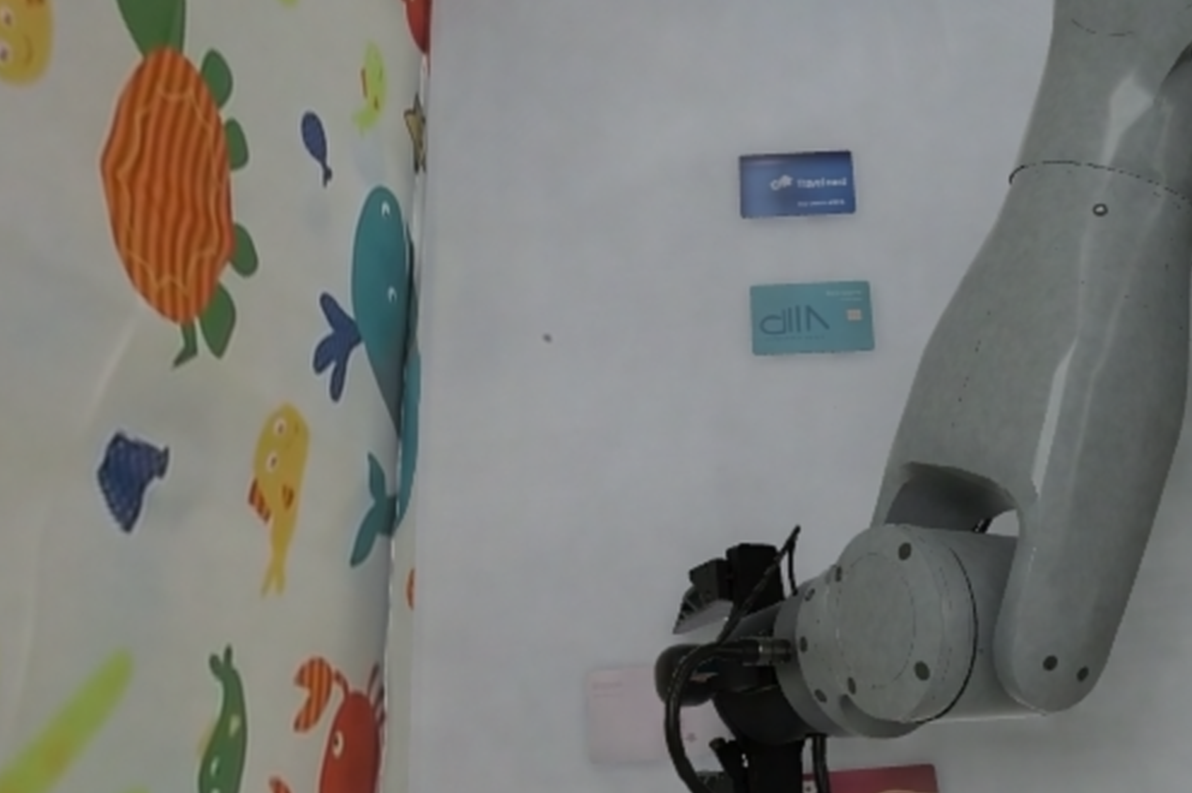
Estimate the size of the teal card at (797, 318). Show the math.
Actual span ≈ 8.5 cm
Endpoints: (752, 320), (872, 315)
Span in pixels = √((872 - 752)² + (320 - 315)²) = 120 px
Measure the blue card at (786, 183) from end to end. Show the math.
Actual span ≈ 8.4 cm
Endpoints: (740, 186), (852, 181)
Span in pixels = √((852 - 740)² + (186 - 181)²) = 112 px
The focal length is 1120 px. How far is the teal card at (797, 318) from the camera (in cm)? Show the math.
Depth = focal length · actual span / span in pixels = 1120 · 8.5 / 120 = 79.3 cm
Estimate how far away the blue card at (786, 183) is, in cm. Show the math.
Depth = focal length · actual span / span in pixels = 1120 · 8.4 / 112 = 84.0 cm
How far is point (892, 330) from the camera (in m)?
0.786
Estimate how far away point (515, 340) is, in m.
0.802
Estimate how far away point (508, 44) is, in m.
0.911
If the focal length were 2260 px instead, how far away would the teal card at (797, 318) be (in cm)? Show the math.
Depth = focal length · actual span / span in pixels = 2260 · 8.5 / 120 = 160.1 cm
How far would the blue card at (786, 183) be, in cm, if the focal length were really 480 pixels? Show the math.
Depth = focal length · actual span / span in pixels = 480 · 8.4 / 112 = 36.0 cm
